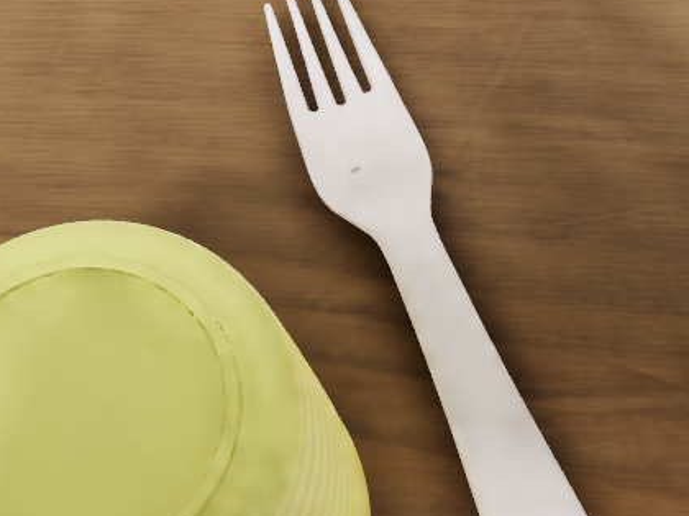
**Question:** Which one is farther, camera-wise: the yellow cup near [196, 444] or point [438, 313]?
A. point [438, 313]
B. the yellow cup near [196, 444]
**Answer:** A

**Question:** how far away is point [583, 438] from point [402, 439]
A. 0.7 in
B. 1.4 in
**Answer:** B

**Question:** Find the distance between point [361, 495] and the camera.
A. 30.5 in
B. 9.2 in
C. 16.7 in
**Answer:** B

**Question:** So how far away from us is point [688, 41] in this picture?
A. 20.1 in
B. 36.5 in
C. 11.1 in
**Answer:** C

